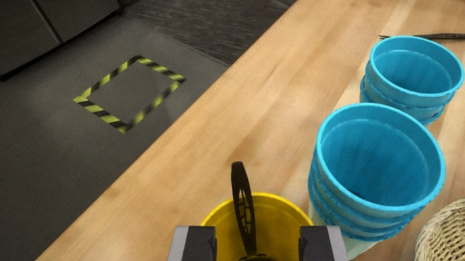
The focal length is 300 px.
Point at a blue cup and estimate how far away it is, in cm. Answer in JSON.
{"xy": [375, 171], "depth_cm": 25.1}
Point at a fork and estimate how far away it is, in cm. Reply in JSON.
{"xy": [238, 175], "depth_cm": 19.6}
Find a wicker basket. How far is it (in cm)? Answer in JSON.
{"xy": [435, 230], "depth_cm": 27.2}
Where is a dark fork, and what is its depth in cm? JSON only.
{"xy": [463, 36], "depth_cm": 51.0}
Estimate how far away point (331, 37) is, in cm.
52.8
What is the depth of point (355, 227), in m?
0.19
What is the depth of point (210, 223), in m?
0.21
